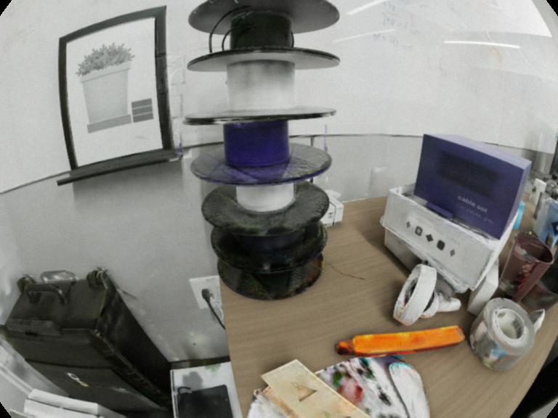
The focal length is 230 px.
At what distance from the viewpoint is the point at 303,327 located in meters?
0.305

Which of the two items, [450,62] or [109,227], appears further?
[450,62]

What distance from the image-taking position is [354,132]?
1.889 ft

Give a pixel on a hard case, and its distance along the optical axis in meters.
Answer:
(68, 330), 0.351 meters

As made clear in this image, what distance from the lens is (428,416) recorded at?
15.4cm

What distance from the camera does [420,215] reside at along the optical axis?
0.325 m

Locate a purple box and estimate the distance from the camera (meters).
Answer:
(463, 165), 0.261 meters

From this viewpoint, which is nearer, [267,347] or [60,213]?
[267,347]

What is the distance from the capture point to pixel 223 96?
45.4 cm

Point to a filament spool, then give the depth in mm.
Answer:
[285,160], 307 mm

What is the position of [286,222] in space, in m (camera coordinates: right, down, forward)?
(0.010, 0.017, 0.303)

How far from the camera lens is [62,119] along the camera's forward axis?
330 millimetres

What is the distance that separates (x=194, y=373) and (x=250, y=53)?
0.729 meters

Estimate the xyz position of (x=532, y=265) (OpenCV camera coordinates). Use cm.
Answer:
(38.7, 8.6, 19.6)

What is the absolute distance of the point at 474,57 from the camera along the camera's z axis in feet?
1.801

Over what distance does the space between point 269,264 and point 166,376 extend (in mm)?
851

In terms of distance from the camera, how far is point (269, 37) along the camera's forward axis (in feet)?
0.732

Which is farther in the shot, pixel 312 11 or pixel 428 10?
pixel 428 10

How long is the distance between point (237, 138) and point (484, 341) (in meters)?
0.440

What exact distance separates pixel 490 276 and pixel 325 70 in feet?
1.777
